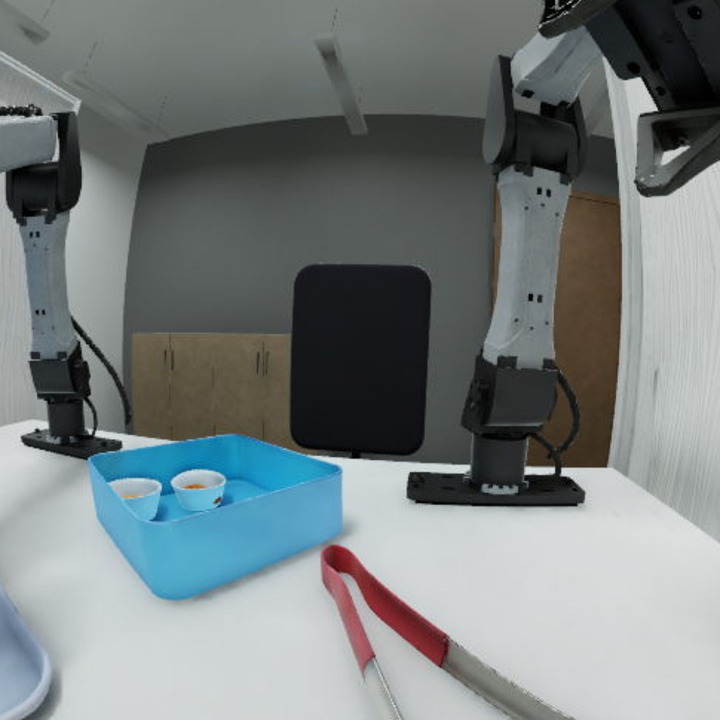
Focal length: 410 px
Question: Is the paper cup at 193,502 or is the spot at pixel 52,550 the farther one from the camera?
Answer: The paper cup at 193,502

Question: I'm trying to figure out if the spot at pixel 318,358 or the blue box at 273,486 is closer to the camera. Which?
Answer: The blue box at 273,486

Question: Which one is farther, camera-wise: the spot at pixel 645,498 or the spot at pixel 498,66?
Answer: The spot at pixel 645,498

Question: Checking: how far is the paper cup at 193,502 from the blue box at 273,486?
Answer: About 3.6 inches

Question: I'm wondering how far the spot at pixel 52,550 is from the spot at pixel 318,358.
Answer: About 44.6 inches

Question: What is the distance between the spot at pixel 435,530 and the spot at pixel 498,66, measured point to point?
Answer: About 18.1 inches

Question: distance from camera to the spot at pixel 296,425?
Answer: About 54.5 inches

Question: What's the z-distance of the spot at pixel 376,511 from the camera?
Answer: About 15.3 inches

